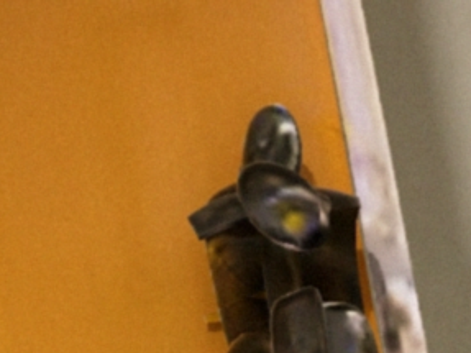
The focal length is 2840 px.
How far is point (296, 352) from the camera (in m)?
0.726
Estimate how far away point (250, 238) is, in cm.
77.0
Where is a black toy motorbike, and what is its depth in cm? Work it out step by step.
Pixel: (279, 314)
Edge pixels: (218, 309), (360, 289)
Apparent size = √((360 - 218)² + (309 - 289)²) = 143 px
Physical size ≈ 3.9 cm
Depth = focal length · physical size / apparent size = 2840 · 3.9 / 143 = 77.5 cm
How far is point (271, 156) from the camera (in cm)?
75.7
